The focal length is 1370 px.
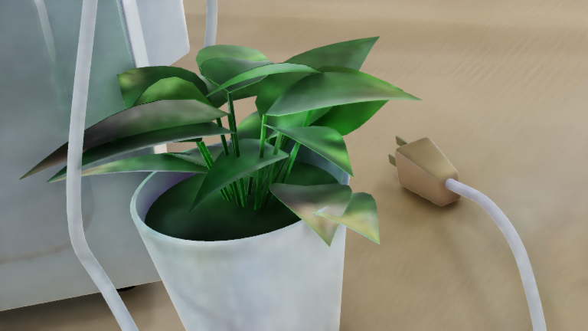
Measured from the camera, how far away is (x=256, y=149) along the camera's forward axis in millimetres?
677

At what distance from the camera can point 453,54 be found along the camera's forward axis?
1037mm

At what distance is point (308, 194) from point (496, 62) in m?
0.38

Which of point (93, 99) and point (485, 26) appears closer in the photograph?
point (93, 99)

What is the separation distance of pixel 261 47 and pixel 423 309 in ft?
1.37

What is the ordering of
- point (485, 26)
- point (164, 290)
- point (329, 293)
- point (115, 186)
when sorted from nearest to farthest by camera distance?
point (329, 293) < point (115, 186) < point (164, 290) < point (485, 26)

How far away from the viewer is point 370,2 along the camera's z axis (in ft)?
3.80

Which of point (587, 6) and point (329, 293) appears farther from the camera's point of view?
point (587, 6)

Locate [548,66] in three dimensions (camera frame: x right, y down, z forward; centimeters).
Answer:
(18.5, -7.2, 99.3)

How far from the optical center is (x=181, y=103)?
64.8cm

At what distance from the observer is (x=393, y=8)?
1139mm

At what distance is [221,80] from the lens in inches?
27.36

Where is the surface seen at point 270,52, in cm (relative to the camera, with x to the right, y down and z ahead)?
(-1.9, -9.0, 109.4)

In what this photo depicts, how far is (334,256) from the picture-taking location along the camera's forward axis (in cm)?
68.2

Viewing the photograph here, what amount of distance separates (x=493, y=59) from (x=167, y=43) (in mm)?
263

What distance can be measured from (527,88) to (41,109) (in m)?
0.39

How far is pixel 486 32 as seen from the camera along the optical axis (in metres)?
1.06

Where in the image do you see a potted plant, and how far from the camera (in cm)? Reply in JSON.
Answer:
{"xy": [267, 232], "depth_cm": 66.8}

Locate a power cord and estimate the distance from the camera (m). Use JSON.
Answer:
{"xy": [442, 188], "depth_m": 0.827}
